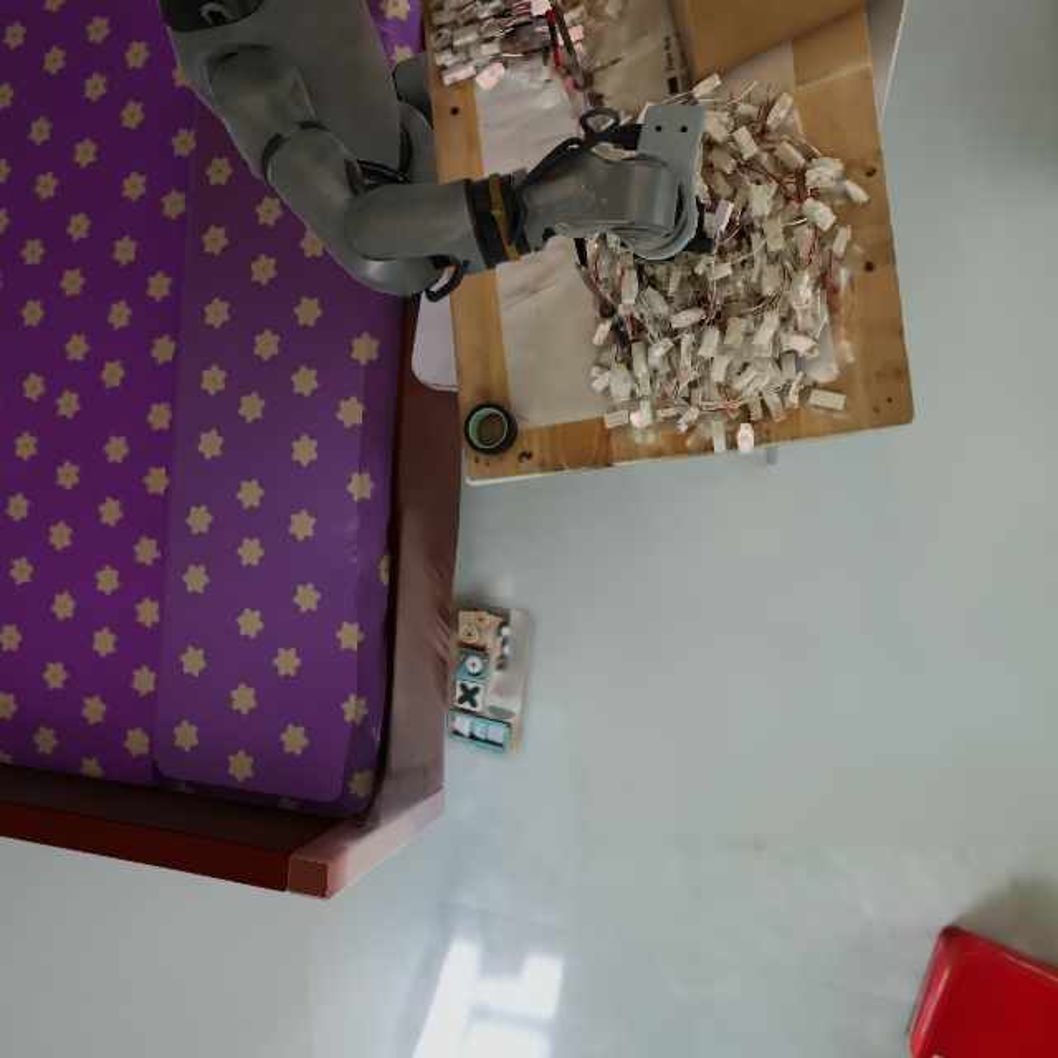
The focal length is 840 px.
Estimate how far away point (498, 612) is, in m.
1.743
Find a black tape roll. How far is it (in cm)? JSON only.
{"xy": [495, 450], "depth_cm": 85.3}
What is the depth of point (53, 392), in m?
1.486
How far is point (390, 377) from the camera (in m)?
1.337
